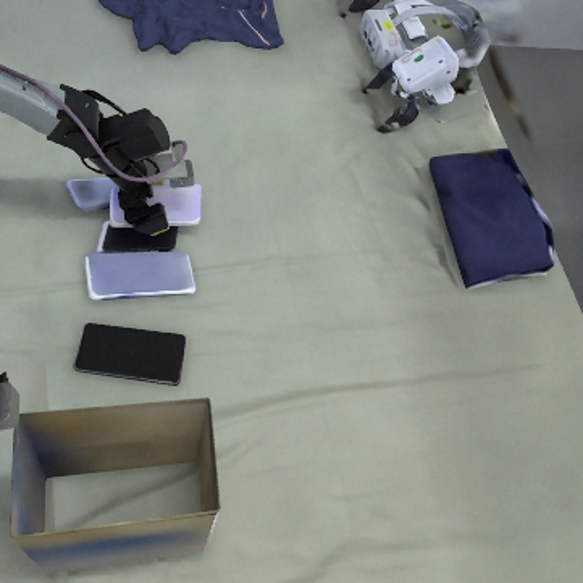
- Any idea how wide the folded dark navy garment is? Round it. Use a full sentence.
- The real width of the folded dark navy garment is about 0.2 m.
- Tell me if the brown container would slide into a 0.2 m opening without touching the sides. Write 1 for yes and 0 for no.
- 0
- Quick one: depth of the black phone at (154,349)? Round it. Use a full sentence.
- From the lens, the black phone at (154,349) is about 1.2 m away.
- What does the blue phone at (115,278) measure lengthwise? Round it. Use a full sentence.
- From one end to the other, the blue phone at (115,278) is roughly 0.2 m.
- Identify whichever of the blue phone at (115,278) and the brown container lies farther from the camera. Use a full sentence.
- Of the blue phone at (115,278) and the brown container, the more distant from the viewpoint is the blue phone.
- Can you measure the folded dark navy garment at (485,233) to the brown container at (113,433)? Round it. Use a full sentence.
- The direct distance between the folded dark navy garment at (485,233) and the brown container at (113,433) works out to 0.8 m.
